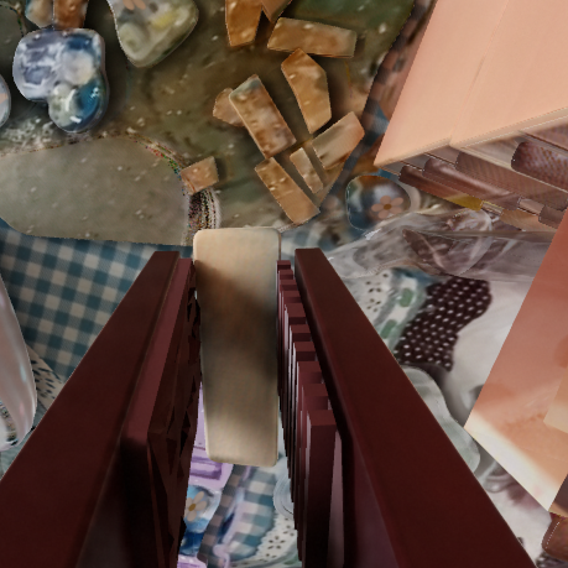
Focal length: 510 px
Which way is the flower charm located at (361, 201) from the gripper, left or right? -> Right.
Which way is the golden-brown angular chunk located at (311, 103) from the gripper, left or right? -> Right.
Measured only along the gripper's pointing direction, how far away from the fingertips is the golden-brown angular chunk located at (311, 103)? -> 8.9 inches.
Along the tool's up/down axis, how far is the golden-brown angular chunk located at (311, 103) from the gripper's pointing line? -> Up: 0.9 inches.
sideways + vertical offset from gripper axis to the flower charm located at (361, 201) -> Right: 2.8 inches, down: 1.2 inches.
